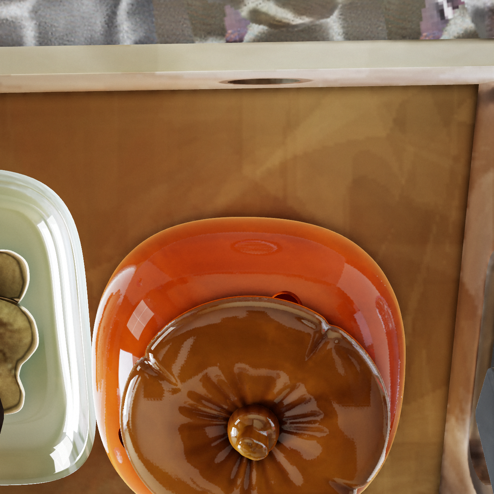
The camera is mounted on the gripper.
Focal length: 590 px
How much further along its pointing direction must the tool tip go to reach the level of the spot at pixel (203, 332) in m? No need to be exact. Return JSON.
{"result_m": 0.02}

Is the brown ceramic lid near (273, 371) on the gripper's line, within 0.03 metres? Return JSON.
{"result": true}

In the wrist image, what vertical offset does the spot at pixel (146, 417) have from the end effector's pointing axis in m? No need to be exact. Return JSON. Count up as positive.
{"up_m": -0.02}

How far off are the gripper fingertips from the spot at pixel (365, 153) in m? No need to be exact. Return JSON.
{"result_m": 0.10}

